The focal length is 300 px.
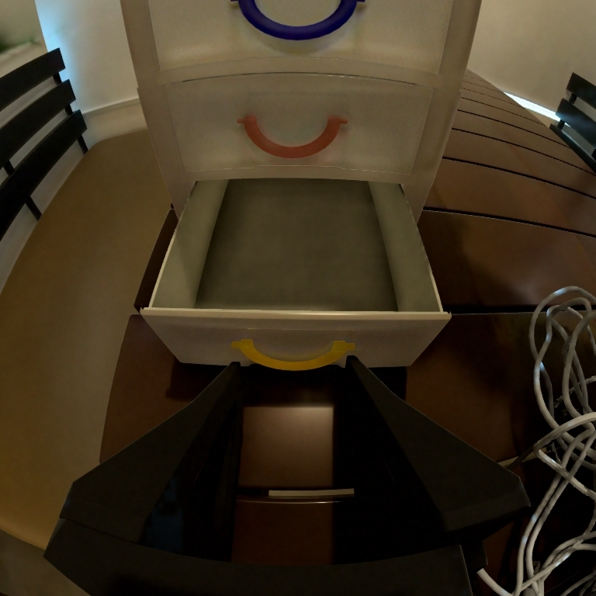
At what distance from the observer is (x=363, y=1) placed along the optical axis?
0.06 metres

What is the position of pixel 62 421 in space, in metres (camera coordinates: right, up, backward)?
(-0.428, -0.225, -0.397)

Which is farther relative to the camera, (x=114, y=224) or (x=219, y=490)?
(x=114, y=224)

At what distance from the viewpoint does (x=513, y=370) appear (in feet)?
0.42

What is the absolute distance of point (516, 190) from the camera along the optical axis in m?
0.22

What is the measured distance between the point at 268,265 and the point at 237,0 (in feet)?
0.40

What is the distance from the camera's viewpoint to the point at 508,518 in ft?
0.11

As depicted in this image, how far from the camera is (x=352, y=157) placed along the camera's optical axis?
118 mm

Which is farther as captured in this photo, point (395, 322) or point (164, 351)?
point (164, 351)

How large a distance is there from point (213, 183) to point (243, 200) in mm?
26

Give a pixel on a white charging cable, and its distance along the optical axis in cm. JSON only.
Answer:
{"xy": [549, 438], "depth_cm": 6.4}

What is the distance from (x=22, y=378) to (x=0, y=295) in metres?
0.33

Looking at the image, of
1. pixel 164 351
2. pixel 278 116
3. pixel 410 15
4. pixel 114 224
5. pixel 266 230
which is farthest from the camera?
pixel 114 224

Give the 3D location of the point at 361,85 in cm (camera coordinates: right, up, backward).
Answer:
(2.3, 7.8, -9.0)

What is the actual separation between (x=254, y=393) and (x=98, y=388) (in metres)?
0.48

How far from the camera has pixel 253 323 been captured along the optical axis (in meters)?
0.09

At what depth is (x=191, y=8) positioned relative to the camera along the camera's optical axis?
6.3 centimetres

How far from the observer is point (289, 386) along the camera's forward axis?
0.13 m
